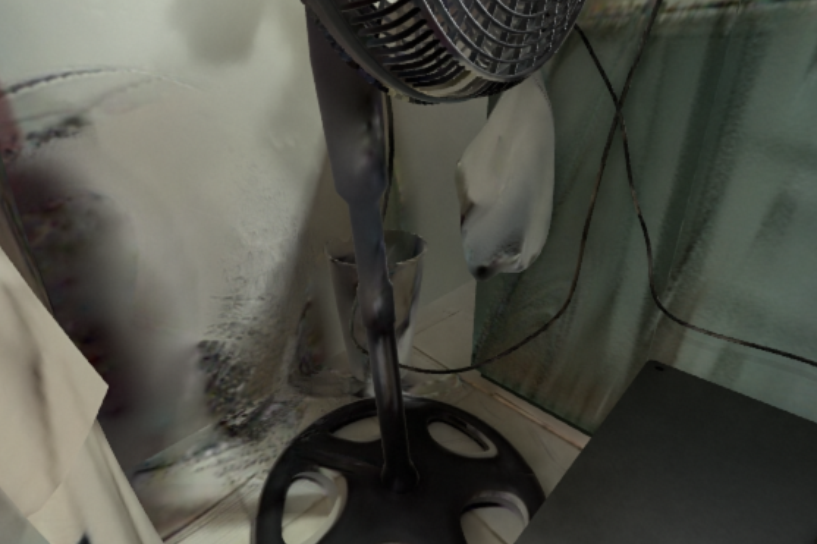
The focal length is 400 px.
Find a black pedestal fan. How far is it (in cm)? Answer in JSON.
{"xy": [392, 477], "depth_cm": 68.6}
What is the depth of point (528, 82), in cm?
66.7
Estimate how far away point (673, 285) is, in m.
0.623
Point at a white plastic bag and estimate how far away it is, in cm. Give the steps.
Location: (499, 223)
Endpoints: (455, 175), (554, 175)
Apparent size = 554 − 455 = 99 px
Physical size ≈ 17.3 cm
Depth = focal length × physical size ÷ apparent size = 400 × 17.3 ÷ 99 = 69.9 cm
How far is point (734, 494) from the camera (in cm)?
43.8
